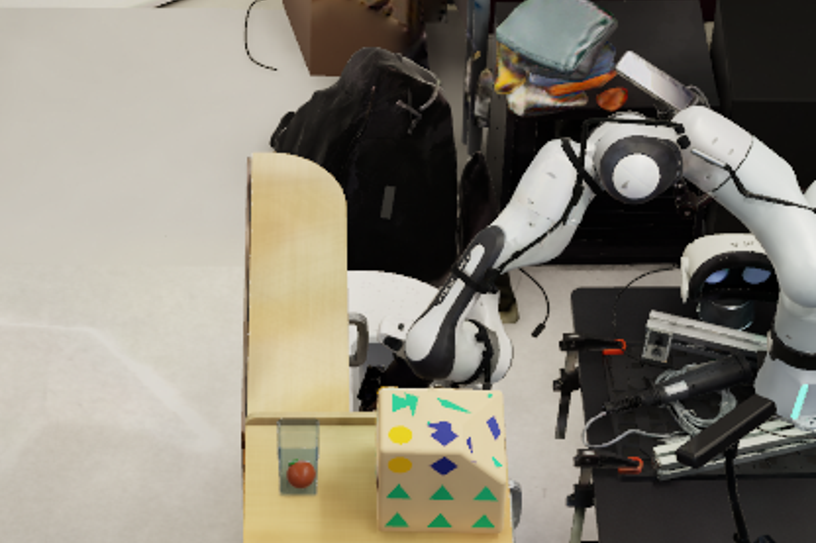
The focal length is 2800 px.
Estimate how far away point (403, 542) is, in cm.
398.4
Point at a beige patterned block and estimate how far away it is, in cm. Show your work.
Pixel: (458, 481)
Endpoints: (440, 388), (440, 532)
Size in pixels = 532 - 388 = 144 px
Physical size: about 20.7 cm
Distance = focal length * physical size / size in pixels = 2800 * 20.7 / 144 = 402.5 cm
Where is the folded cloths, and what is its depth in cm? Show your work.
Pixel: (548, 48)
Endpoints: (506, 97), (602, 8)
Size in pixels = sqrt((602 - 506)^2 + (97 - 8)^2) = 131 px
Physical size: about 26.9 cm
Distance = focal length * physical size / size in pixels = 2800 * 26.9 / 131 = 575.0 cm
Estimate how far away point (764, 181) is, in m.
4.20
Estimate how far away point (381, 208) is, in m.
5.62
